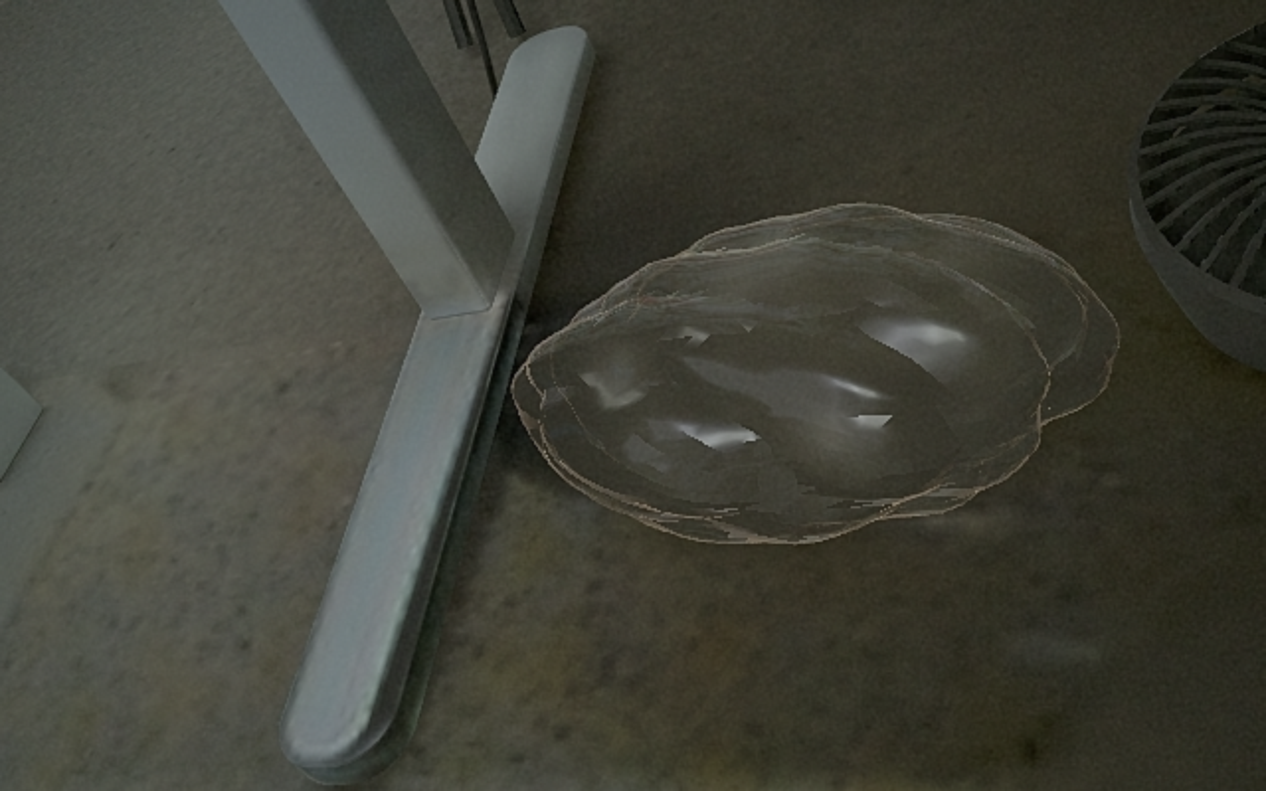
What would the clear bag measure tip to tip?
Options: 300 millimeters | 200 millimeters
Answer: 300 millimeters
